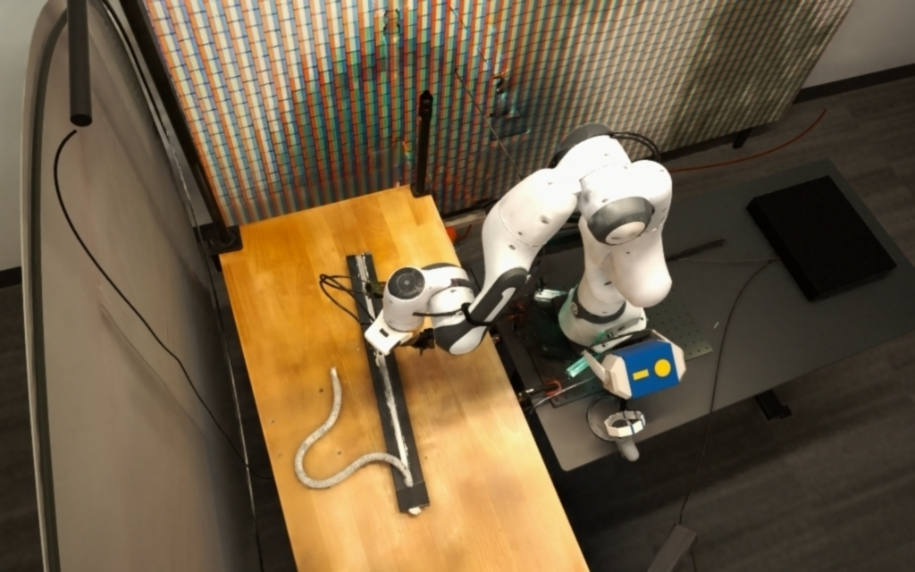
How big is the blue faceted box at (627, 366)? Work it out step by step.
Actual size: about 19.6 cm
Edges: (597, 376), (680, 349)
Size in the image = sqrt((680 - 597)^2 + (376 - 349)^2) = 87 px
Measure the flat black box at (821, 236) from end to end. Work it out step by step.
Actual size: about 33.6 cm
Edges: (787, 186), (854, 285)
Size in the image = sqrt((854 - 787)^2 + (285 - 186)^2) = 120 px
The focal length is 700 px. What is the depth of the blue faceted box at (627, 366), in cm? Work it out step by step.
Depth = focal length * actual size / size in the image = 700 * 19.6 / 87 = 157.7 cm
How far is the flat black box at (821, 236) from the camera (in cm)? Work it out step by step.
Depth = focal length * actual size / size in the image = 700 * 33.6 / 120 = 196.0 cm
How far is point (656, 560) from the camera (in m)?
1.10
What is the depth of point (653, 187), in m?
1.20
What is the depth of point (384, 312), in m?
1.42
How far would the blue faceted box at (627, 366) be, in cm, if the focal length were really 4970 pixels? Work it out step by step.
Depth = focal length * actual size / size in the image = 4970 * 19.6 / 87 = 1119.7 cm
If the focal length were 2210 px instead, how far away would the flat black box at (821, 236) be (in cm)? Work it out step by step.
Depth = focal length * actual size / size in the image = 2210 * 33.6 / 120 = 618.8 cm
